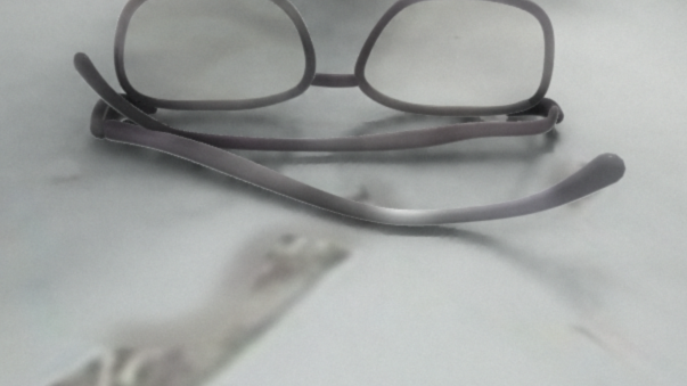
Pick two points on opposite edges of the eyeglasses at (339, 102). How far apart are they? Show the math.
Actual span: about 14.5 cm
Edges: (94, 91), (562, 112)
Apparent span = sqrt((562 - 94)^2 + (112 - 91)^2) = 468 px
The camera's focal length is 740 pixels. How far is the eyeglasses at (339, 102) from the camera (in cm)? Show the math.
Distance = focal length * actual span / apparent span = 740 * 14.5 / 468 = 22.9 cm
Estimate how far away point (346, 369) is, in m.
0.158
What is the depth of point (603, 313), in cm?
17.6
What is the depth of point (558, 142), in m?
0.239
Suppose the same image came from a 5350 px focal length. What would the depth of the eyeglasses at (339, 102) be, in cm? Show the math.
Distance = focal length * actual span / apparent span = 5350 * 14.5 / 468 = 165.8 cm
